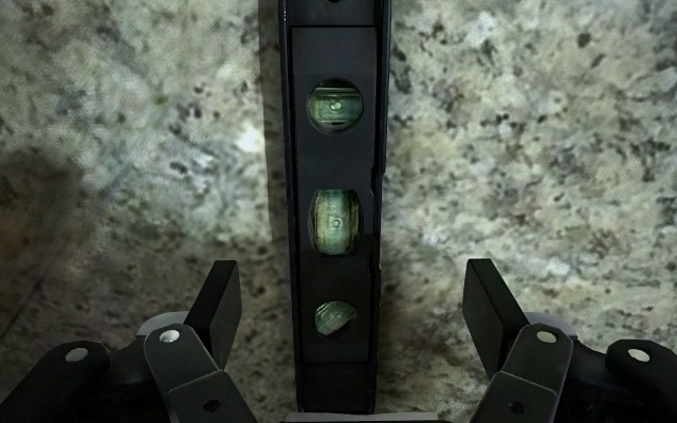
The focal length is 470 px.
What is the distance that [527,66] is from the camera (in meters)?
0.183

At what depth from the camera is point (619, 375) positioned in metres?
0.102

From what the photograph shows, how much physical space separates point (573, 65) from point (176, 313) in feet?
0.555

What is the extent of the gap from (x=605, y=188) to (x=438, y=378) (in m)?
0.121

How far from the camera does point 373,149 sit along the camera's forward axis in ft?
0.583

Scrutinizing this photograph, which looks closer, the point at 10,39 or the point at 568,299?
the point at 10,39

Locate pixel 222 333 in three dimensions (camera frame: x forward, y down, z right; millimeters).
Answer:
(131, 34, -32)

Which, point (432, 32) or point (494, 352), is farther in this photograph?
point (432, 32)

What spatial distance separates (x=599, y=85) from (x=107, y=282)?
0.227 metres

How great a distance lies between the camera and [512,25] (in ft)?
0.580

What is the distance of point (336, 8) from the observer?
164 millimetres

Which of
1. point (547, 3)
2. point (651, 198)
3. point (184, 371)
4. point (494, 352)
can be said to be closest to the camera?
point (184, 371)

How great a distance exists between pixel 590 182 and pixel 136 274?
205mm

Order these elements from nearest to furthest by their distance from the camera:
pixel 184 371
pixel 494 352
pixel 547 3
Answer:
pixel 184 371, pixel 494 352, pixel 547 3

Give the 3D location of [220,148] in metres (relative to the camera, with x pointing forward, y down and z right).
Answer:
(0.192, -0.026, -0.048)

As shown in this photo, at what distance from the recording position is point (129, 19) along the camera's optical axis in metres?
0.173

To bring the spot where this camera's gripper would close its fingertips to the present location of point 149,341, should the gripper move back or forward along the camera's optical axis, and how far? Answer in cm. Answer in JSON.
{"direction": "back", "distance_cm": 5.6}

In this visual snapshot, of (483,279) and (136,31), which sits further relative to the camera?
(136,31)

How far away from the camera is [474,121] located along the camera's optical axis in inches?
7.49

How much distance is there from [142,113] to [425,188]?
12.0 centimetres

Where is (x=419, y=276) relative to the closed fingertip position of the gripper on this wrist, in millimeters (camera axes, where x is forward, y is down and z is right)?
(54, 9, 33)

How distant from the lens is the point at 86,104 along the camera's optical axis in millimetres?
184

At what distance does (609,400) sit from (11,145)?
0.221 metres

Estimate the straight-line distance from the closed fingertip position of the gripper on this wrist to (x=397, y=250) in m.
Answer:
0.053

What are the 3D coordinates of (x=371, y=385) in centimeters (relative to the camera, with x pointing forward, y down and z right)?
(22.3, 8.3, 1.6)

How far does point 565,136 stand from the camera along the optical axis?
194mm

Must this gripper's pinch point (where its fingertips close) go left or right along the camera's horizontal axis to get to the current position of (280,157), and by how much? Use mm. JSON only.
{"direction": "left", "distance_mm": 28}
